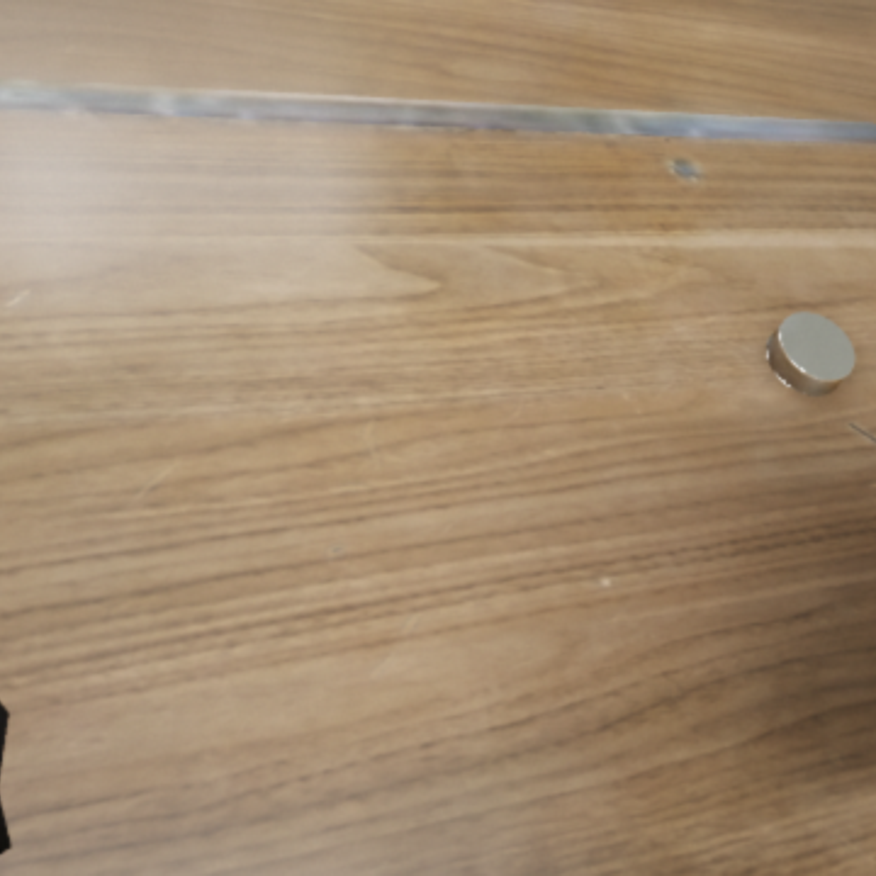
depth at the bottle cap	15 inches.
